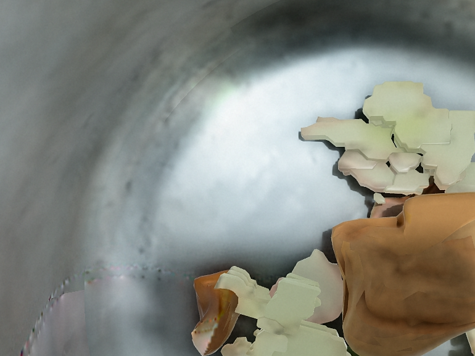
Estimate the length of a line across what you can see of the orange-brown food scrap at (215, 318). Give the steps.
Real size ≈ 2.9 cm
Opposite edges: (214, 352), (218, 272)
Apparent size = √((218 - 214)² + (352 - 272)²) = 80 px
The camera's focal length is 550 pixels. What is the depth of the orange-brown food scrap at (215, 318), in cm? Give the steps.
Distance = focal length × real size / apparent size = 550 × 2.9 / 80 = 19.9 cm
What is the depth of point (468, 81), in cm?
19.8
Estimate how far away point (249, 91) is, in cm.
20.2
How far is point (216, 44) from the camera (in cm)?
19.2
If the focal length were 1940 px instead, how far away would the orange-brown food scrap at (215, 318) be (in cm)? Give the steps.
Distance = focal length × real size / apparent size = 1940 × 2.9 / 80 = 70.3 cm
